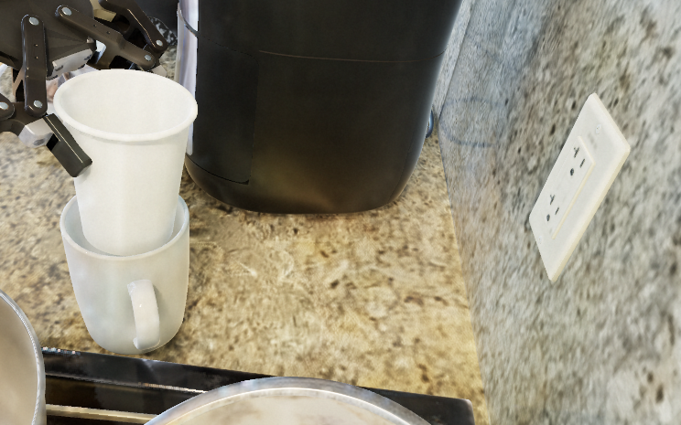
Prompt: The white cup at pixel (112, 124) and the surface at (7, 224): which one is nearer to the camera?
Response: The white cup at pixel (112, 124), I think.

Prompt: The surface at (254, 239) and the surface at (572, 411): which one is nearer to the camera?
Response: The surface at (572, 411), I think.

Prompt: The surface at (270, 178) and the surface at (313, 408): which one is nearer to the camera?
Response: The surface at (313, 408), I think.

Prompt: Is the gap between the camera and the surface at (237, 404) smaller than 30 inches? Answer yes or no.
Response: yes

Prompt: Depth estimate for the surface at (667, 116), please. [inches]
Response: Roughly 12.1 inches from the viewpoint.

